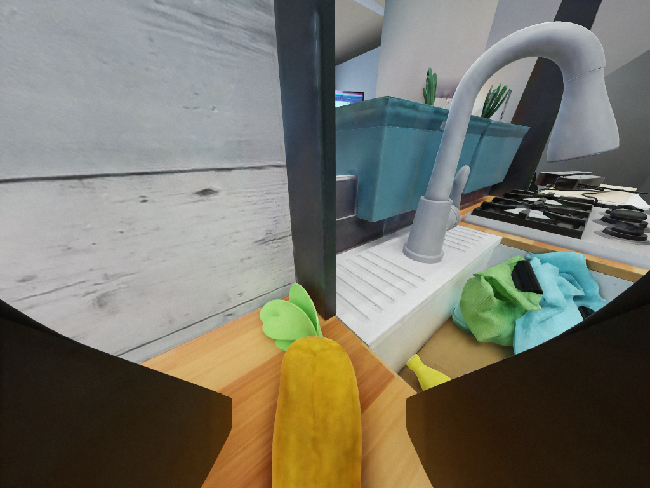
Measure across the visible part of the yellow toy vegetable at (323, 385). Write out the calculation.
Physical size ~ 3.8 cm
Edges: (279, 389), (357, 383)
Size in the image = sqrt((357 - 279)**2 + (389 - 383)**2) = 78 px
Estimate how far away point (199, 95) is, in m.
0.11
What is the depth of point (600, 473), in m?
0.02
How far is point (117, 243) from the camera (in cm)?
10.8
